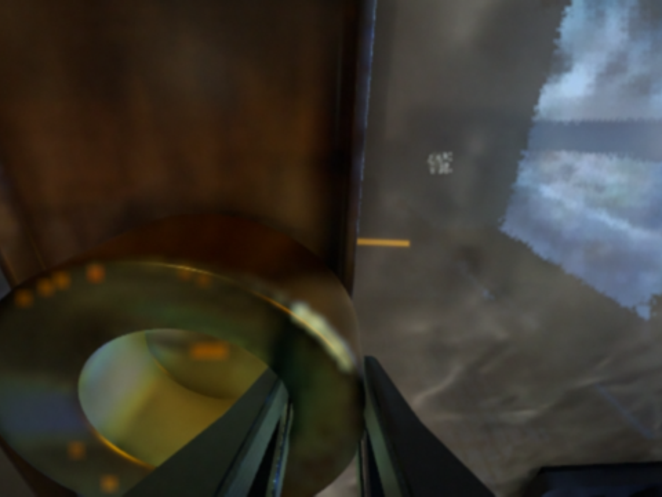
Range to the point at (106,489), in cm? Round it. Write numbers in words.

nine centimetres

which is deeper the point at (237,106) or the point at (215,378)

the point at (215,378)

How far does the point at (286,262) lie from the point of view of this shot, in cm? Round it. Write numbers in words.

seven centimetres

What's the z-distance of the point at (335,465) from the camera, in cm? Round it. Write numbers in words.

eight centimetres

Based on this photo, what's the distance between the point at (335,465) and the point at (142,167), in cm? Round it. Write numbers in words.

eleven centimetres

Based on this photo, what's the distance between the point at (327,196) and the point at (237,106), in cm? Round it. Write numbers in words.

four centimetres

